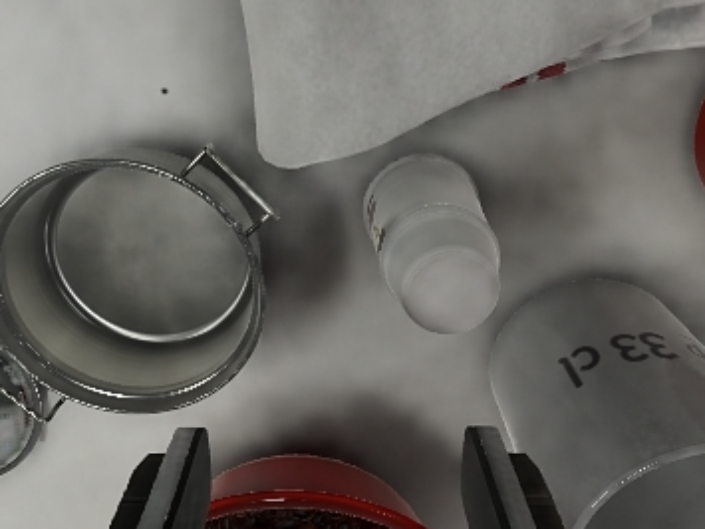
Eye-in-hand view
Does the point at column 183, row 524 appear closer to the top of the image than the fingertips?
No.
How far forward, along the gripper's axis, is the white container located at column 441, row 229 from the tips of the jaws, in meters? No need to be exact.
The white container located at column 441, row 229: 0.05 m.
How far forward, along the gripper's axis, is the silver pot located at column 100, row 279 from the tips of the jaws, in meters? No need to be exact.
The silver pot located at column 100, row 279: 0.11 m.
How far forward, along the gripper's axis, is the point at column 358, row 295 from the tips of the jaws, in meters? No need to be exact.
The point at column 358, row 295: 0.11 m.
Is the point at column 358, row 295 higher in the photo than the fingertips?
Yes.
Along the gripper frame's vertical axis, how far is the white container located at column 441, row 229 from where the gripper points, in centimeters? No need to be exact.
Shift 4 cm up.
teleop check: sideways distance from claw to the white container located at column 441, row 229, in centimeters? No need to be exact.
3 cm to the right or so.
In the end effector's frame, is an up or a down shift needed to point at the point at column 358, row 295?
It's down.
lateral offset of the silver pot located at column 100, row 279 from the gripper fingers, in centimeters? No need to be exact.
Something like 10 cm to the left.
